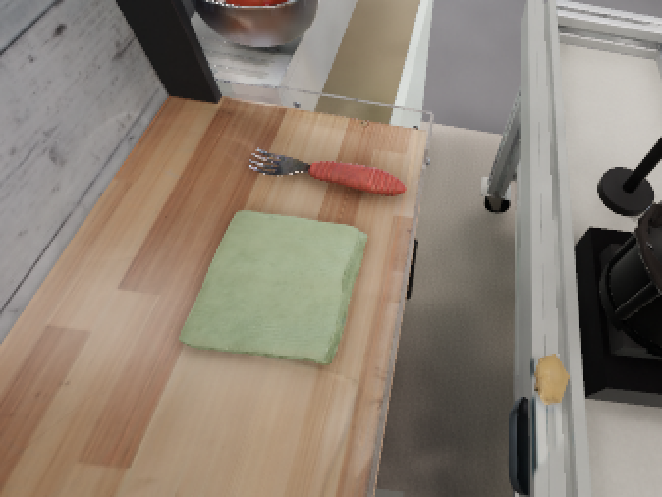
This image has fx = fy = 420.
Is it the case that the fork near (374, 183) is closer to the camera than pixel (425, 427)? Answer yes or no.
Yes.
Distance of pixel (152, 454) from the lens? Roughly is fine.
I'd estimate 12 inches.
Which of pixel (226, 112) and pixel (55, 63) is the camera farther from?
That would be pixel (226, 112).
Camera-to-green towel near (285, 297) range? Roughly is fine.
13 inches from the camera.
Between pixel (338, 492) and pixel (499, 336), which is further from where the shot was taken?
Pixel (499, 336), it's more distant.
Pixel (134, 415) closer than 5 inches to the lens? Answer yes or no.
No.
